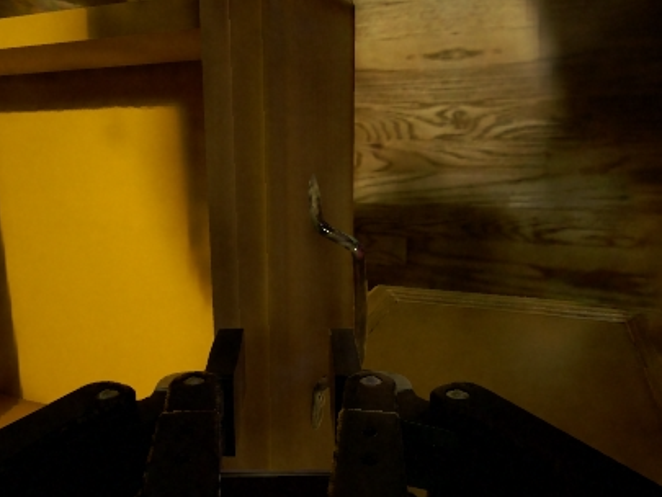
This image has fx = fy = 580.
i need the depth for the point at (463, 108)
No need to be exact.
100 centimeters from the camera.
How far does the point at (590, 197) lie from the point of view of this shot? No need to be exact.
Maybe 96 centimeters.
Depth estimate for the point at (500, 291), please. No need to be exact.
Roughly 104 centimeters.
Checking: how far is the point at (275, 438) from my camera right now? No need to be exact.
That's 25 centimeters.
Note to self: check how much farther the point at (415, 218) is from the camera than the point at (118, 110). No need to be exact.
The point at (415, 218) sits 71 centimeters further back.
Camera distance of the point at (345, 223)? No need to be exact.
I'd say 32 centimeters.
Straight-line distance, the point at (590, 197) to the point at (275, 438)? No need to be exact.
I'd say 85 centimeters.
